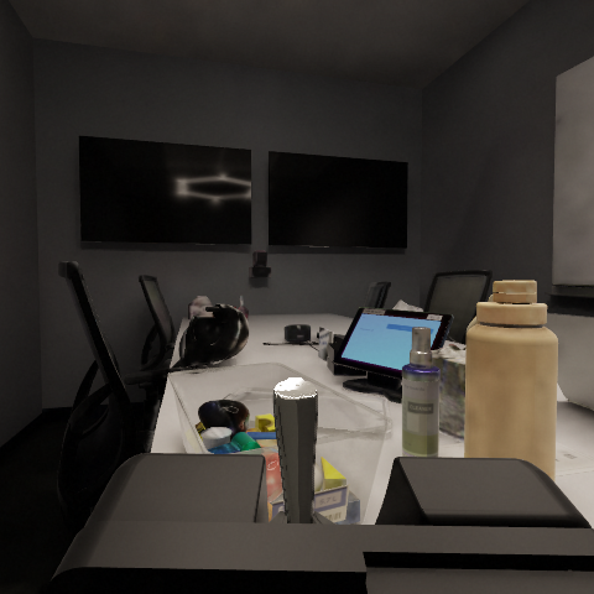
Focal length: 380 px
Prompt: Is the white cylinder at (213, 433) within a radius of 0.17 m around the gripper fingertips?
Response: No.

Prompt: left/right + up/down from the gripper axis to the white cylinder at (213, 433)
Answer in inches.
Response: 4.0 to the left, 8.9 down

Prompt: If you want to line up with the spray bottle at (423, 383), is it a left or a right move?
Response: right

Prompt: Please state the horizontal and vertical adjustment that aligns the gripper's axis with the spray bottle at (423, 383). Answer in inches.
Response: 7.3 to the right, 5.8 down

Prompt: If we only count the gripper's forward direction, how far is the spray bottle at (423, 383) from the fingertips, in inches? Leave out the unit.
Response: 13.2

